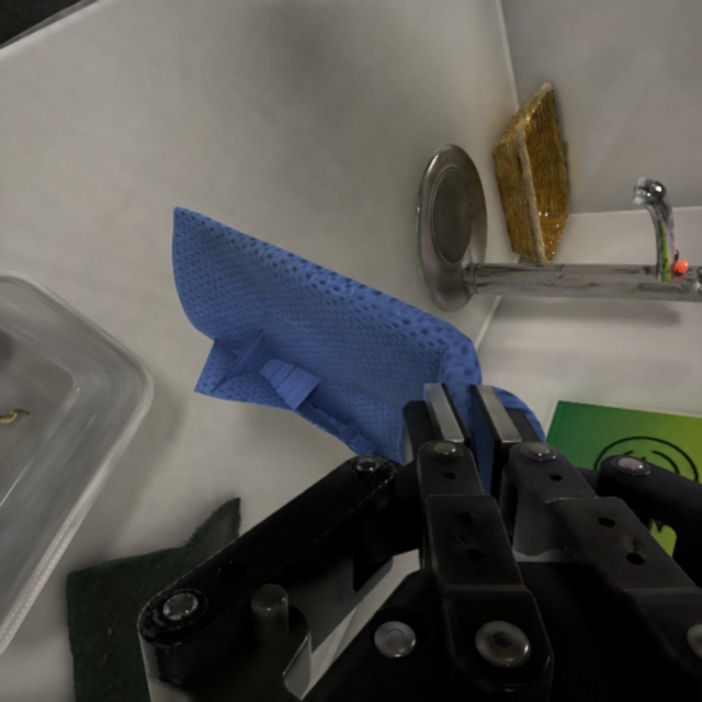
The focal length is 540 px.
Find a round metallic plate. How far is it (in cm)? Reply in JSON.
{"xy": [445, 201], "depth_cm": 69.4}
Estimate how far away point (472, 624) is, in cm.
6.8
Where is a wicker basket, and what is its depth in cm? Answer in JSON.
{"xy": [529, 207], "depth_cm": 82.9}
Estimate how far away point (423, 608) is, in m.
0.082
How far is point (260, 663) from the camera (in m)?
0.080
